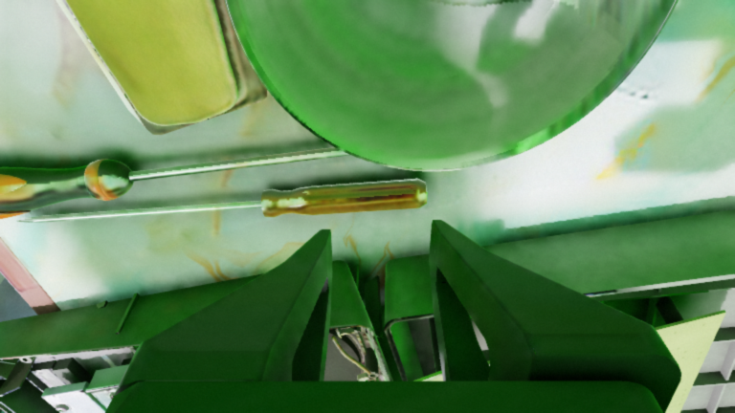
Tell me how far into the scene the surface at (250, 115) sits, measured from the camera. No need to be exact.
About 22 cm from the camera.
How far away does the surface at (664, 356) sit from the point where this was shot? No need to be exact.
6 cm from the camera.
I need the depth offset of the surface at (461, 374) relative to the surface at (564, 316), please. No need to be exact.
Around 4 cm deeper.
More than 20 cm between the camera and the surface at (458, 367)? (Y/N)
N
